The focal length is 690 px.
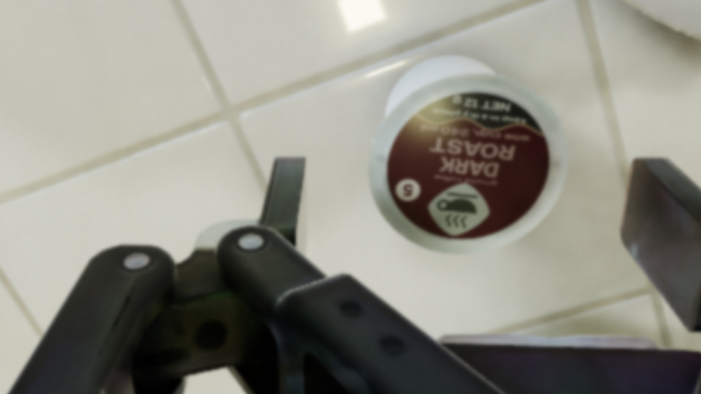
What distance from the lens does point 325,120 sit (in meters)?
0.221

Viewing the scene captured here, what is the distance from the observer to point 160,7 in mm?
205

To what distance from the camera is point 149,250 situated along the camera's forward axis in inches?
4.49

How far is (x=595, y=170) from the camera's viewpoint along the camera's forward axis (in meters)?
0.229

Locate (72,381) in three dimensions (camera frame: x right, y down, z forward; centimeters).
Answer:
(-3.5, 2.3, 8.5)

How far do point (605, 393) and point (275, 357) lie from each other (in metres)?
0.058

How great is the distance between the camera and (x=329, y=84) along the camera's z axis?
0.216 metres

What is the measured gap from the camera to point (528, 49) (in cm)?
21.2

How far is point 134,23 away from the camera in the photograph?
0.681 feet

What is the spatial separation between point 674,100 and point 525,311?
0.087m

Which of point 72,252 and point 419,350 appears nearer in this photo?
point 419,350

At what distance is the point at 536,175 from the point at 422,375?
108 millimetres

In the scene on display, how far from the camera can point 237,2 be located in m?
0.205

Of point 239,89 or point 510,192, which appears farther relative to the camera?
point 239,89

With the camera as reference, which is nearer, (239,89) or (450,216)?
(450,216)

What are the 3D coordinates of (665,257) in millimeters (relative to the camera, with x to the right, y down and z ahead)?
(64, 12, 146)

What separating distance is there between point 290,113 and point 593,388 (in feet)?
0.487

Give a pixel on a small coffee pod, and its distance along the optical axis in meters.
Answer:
[484, 136], 0.174 meters
